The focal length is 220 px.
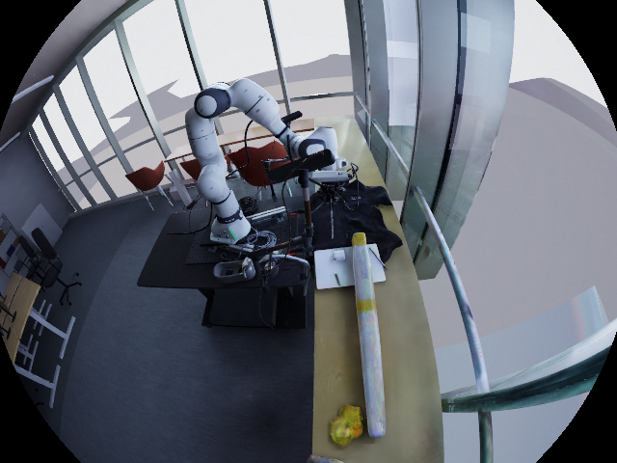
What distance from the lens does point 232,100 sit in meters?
0.61

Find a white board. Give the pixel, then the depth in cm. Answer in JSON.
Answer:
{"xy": [325, 264], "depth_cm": 98.9}

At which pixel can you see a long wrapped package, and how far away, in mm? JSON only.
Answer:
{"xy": [361, 253], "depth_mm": 932}

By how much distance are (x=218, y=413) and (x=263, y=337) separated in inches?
27.11

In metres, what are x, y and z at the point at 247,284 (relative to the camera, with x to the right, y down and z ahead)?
(-0.272, 0.233, 0.948)

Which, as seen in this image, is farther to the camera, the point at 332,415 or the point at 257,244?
the point at 257,244

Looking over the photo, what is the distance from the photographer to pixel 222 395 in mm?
1185

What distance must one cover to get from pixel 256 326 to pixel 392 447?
117.7cm

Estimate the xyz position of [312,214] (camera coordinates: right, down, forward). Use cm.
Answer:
(2.3, -9.1, 120.1)

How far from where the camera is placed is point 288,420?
3.459ft

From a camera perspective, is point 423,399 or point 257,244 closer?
point 423,399

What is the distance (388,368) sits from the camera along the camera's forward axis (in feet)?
2.17

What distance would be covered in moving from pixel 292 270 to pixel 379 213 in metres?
0.53

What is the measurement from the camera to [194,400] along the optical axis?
115.0 cm

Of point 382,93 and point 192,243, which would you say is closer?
point 192,243

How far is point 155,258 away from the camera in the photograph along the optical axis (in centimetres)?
113.0

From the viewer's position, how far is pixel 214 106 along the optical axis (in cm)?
57.1

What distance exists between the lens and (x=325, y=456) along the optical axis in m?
0.47

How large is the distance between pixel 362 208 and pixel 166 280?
1140 millimetres
